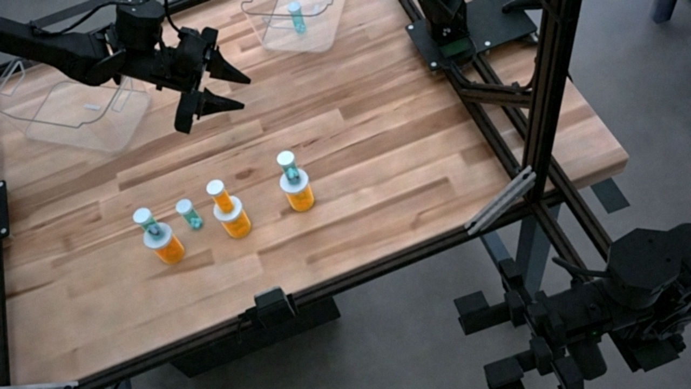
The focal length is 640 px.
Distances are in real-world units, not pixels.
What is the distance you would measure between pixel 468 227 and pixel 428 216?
0.218ft

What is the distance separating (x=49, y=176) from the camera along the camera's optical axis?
3.925ft

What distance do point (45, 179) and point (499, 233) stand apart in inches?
48.80

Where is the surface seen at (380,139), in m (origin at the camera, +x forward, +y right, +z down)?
(1.122, 0.061, -0.096)

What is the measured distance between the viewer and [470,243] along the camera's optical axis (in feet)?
6.205

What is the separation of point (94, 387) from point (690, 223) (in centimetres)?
84.1

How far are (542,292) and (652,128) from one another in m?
1.529

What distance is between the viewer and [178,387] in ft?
5.913

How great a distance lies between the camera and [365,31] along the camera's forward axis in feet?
4.151

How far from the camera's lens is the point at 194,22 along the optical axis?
4.452 ft

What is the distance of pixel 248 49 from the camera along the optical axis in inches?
50.76

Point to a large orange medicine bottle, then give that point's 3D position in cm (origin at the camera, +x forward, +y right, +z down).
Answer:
(238, 226), at (103.1, -17.2, 5.1)

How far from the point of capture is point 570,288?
70.1cm

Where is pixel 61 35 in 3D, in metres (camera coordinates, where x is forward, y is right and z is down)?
(0.963, -0.427, -0.239)

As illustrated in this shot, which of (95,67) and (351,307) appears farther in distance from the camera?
(351,307)

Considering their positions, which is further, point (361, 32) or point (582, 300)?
point (361, 32)

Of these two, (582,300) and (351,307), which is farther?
(351,307)

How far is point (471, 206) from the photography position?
1026mm
